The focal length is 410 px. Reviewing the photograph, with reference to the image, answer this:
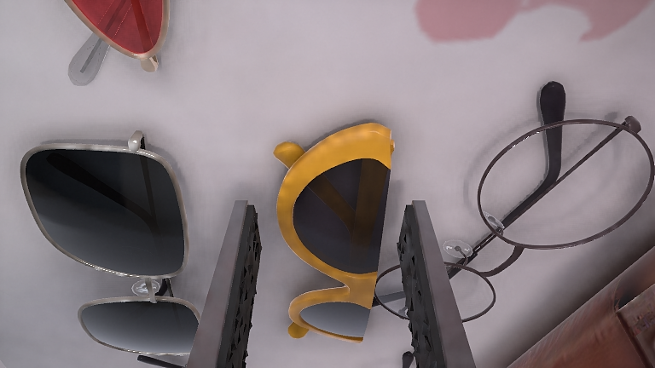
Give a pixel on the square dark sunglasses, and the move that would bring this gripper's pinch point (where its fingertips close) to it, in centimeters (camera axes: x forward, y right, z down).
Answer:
[77,198], offset (-0.1, -8.4, -0.9)

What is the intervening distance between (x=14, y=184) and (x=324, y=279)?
0.421ft

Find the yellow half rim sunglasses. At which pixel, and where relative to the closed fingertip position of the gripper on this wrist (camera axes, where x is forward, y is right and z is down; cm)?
(328, 232), offset (0.8, 0.0, 0.3)

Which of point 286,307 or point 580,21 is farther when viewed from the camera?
point 286,307

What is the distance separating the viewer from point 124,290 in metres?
0.200

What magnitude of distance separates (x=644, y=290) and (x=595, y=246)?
1.03 inches

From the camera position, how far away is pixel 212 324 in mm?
101

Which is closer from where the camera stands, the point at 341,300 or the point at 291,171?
the point at 291,171

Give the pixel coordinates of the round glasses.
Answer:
(556,161)

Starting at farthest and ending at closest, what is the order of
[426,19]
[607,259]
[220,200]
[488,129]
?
1. [607,259]
2. [220,200]
3. [488,129]
4. [426,19]

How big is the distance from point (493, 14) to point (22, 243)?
0.196 metres

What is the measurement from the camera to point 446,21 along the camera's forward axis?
0.109 meters

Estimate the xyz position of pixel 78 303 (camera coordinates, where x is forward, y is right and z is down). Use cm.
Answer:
(20.8, -12.5, 6.0)

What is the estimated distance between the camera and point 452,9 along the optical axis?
0.352ft

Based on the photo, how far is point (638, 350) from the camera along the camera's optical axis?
15.1 cm

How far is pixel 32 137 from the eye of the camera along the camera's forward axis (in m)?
0.136

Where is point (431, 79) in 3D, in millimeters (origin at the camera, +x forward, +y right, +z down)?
(121, 31, -31)

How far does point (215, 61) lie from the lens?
11.7cm

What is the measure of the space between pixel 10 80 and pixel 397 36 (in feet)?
0.369

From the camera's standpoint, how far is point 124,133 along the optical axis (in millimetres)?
134
